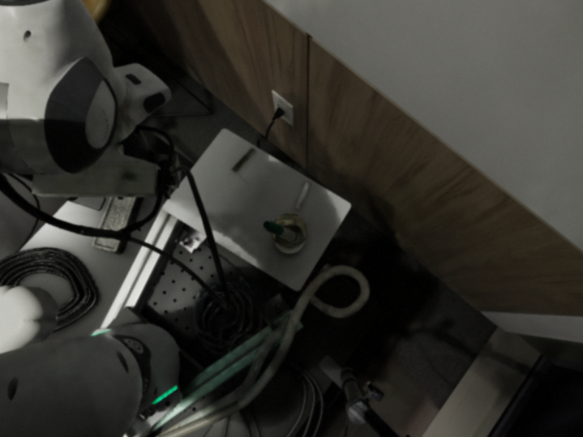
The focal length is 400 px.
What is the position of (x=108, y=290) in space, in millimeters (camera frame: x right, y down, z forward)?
(-343, 138, 805)

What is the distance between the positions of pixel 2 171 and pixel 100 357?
190 mm

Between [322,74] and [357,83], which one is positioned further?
[322,74]

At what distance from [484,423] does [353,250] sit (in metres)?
0.859

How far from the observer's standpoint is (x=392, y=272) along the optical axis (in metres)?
1.626

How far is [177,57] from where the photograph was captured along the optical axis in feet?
5.681

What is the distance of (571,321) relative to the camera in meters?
1.023

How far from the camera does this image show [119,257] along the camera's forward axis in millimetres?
818

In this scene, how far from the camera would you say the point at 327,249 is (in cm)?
75.8

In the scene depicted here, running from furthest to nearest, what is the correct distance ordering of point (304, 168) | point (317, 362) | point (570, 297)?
point (304, 168) → point (570, 297) → point (317, 362)

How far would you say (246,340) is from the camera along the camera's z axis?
2.452 ft

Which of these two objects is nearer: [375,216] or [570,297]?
[570,297]

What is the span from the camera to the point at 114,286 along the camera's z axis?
31.74 inches

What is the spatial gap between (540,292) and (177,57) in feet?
5.285

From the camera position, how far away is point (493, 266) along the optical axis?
1103 millimetres

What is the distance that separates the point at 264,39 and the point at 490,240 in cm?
76.8

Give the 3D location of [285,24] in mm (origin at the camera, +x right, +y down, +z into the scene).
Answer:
(-10, -422, 882)
